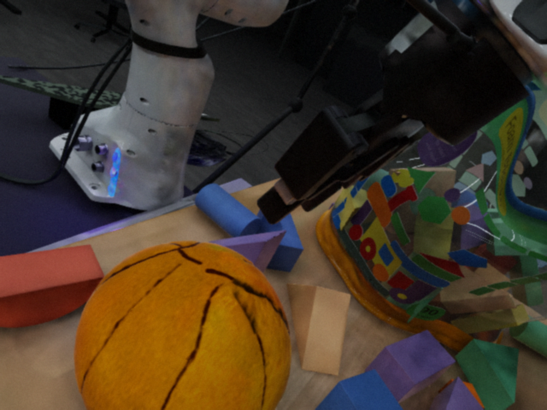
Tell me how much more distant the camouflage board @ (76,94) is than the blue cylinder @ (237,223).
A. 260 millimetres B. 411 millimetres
A.
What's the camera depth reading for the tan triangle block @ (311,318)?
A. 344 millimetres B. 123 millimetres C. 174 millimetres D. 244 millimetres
A.
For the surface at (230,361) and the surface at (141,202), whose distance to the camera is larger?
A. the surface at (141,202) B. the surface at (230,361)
A.
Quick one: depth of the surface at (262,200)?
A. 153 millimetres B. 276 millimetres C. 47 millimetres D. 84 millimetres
B.
